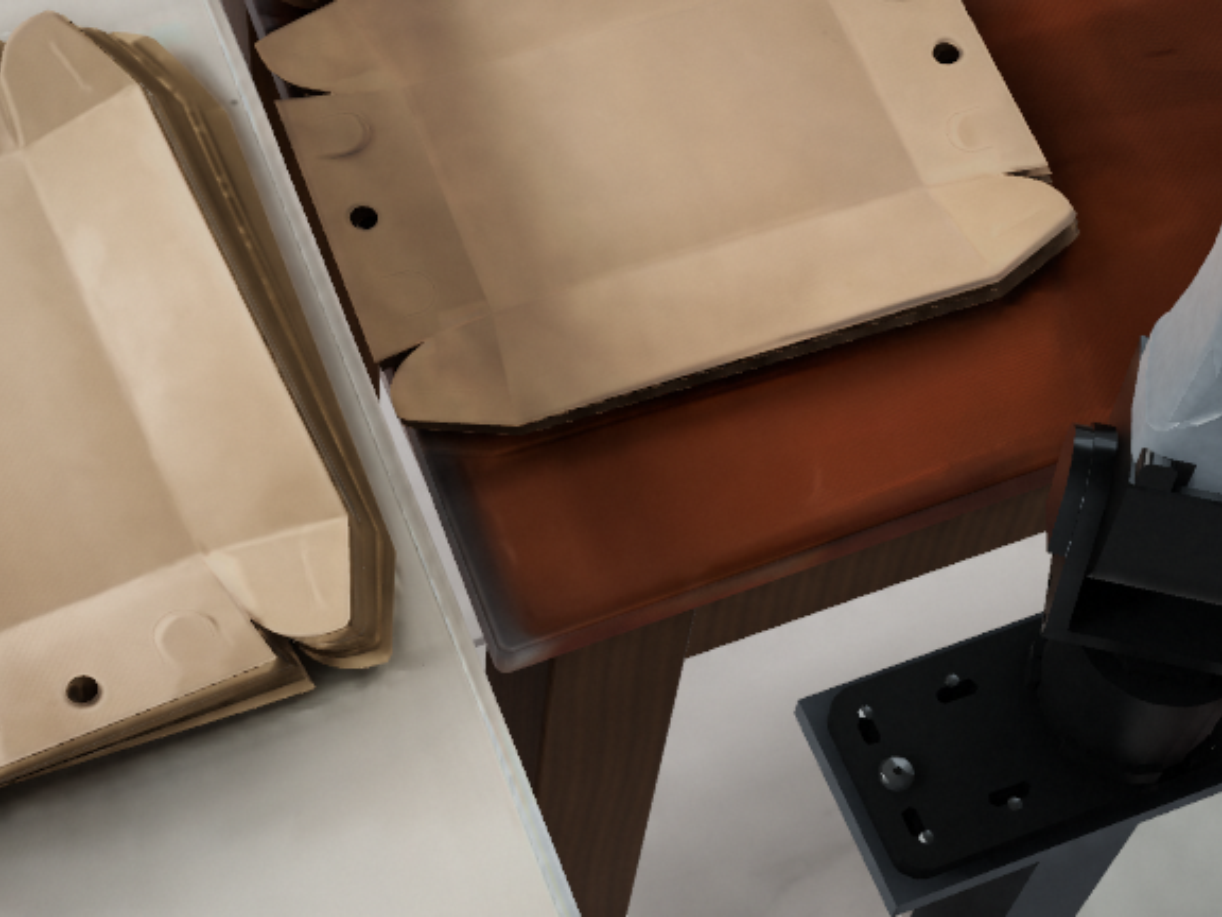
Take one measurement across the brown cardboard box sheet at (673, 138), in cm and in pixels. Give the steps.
Actual size ~ 27.4 cm
Endpoints: (329, 242), (983, 46)
Size in pixels = sqrt((983 - 329)**2 + (242 - 46)**2) = 683 px
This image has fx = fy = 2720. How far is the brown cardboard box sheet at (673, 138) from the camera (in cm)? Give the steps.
Distance = focal length * actual size / size in pixels = 2720 * 27.4 / 683 = 109.1 cm
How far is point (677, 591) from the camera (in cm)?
98.3
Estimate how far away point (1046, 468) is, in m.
1.013
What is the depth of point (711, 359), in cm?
101.1
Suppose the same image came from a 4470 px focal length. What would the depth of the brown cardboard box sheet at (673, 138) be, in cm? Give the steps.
Distance = focal length * actual size / size in pixels = 4470 * 27.4 / 683 = 179.3 cm
